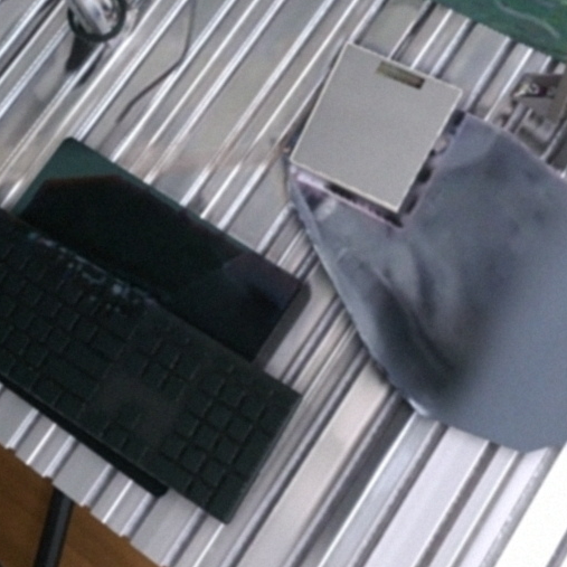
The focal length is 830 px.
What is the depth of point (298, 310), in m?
0.692
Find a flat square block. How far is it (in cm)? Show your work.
Pixel: (383, 102)
Edge pixels: (318, 98), (430, 151)
Span in the image = √((430 - 318)² + (151 - 98)²) = 124 px
True span ≈ 10.8 cm
Depth = focal length × true span / span in the image = 830 × 10.8 / 124 = 72.3 cm
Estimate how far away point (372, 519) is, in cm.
64.2
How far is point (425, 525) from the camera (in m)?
0.637
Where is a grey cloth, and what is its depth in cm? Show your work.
Pixel: (514, 248)
Edge pixels: (385, 374), (554, 170)
Span in the image = √((554 - 385)² + (374 - 170)²) = 265 px
True span ≈ 22.2 cm
Depth = focal length × true span / span in the image = 830 × 22.2 / 265 = 69.5 cm
